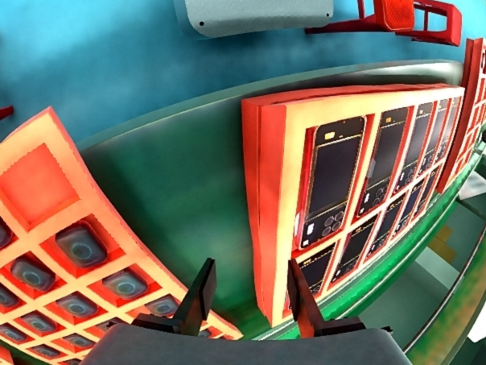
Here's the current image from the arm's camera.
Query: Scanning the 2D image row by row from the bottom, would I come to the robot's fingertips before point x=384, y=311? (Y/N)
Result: N
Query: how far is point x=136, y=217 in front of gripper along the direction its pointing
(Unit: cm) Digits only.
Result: 1.0
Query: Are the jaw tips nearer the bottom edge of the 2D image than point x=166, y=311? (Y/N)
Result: N
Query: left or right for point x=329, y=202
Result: right
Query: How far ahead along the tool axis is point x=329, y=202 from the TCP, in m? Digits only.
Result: 0.066
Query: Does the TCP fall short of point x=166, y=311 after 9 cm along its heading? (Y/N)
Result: N
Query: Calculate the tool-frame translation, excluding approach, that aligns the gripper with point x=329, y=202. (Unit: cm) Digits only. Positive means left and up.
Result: -8.7, 5.0
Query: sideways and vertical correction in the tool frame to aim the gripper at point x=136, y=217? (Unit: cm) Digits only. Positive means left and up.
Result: 11.0, 4.6
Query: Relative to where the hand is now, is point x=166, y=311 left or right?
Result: left
